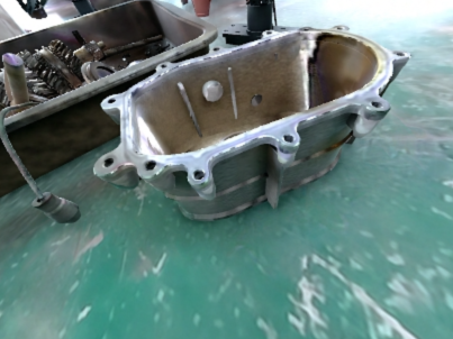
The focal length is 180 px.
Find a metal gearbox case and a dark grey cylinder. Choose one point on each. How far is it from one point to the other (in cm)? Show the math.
Metal gearbox case: pixel (242, 101), depth: about 26.0 cm
Dark grey cylinder: pixel (57, 211), depth: about 19.6 cm
Difference in the image plane: about 24.7 cm
Depth difference = 26.0 - 19.6 = 6.4 cm
Distance = sqrt(difference in the image plane^2 + depth difference^2) = sqrt(24.7^2 + 6.4^2) = 25.5 cm
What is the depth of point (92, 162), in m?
0.307
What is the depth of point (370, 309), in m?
0.158
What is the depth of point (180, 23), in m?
0.393
